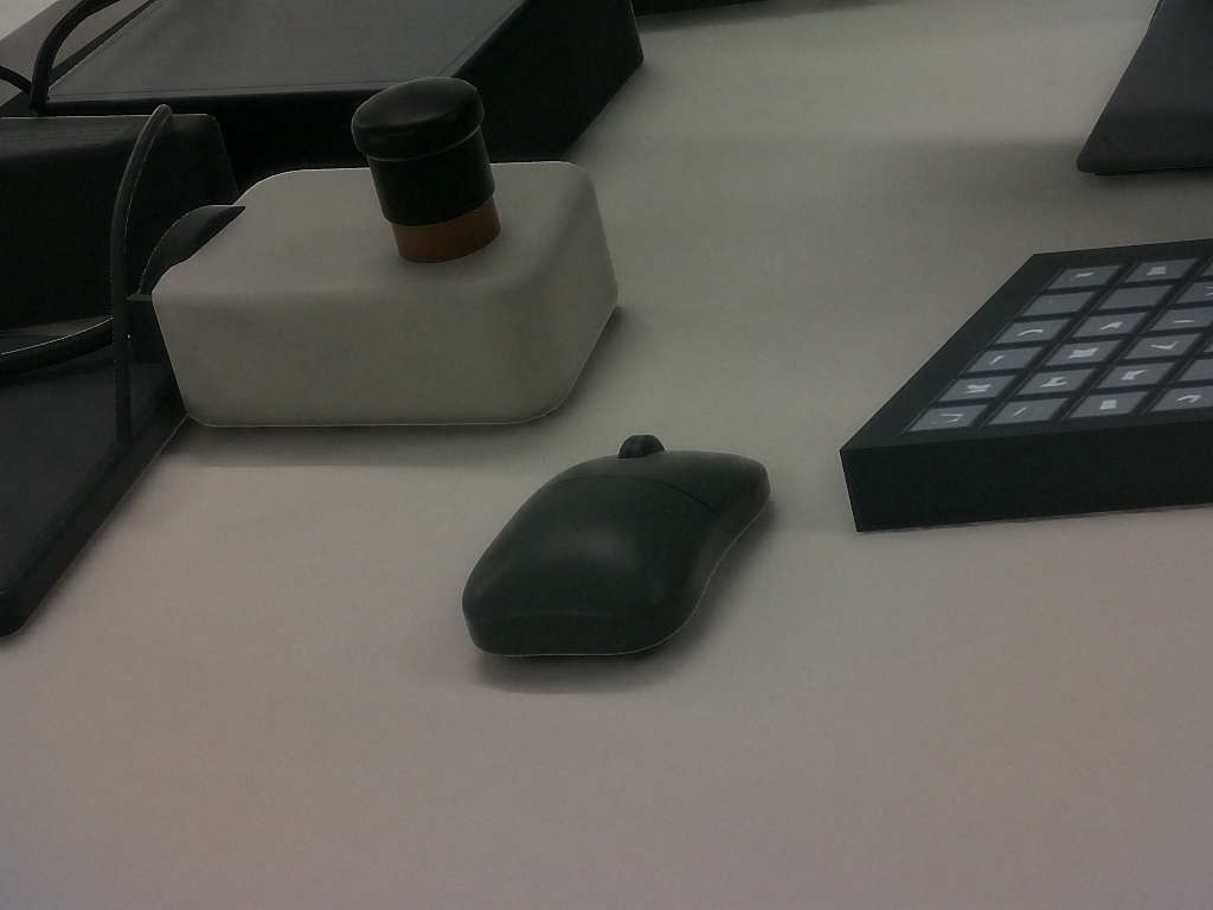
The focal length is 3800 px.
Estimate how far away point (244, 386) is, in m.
1.006
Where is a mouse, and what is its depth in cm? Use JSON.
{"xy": [597, 544], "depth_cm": 86.0}
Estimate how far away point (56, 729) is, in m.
0.892
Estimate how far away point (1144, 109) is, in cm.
105.9
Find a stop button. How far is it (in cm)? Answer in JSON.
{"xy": [399, 264], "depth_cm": 98.6}
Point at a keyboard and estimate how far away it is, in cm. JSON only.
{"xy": [1108, 370], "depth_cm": 89.4}
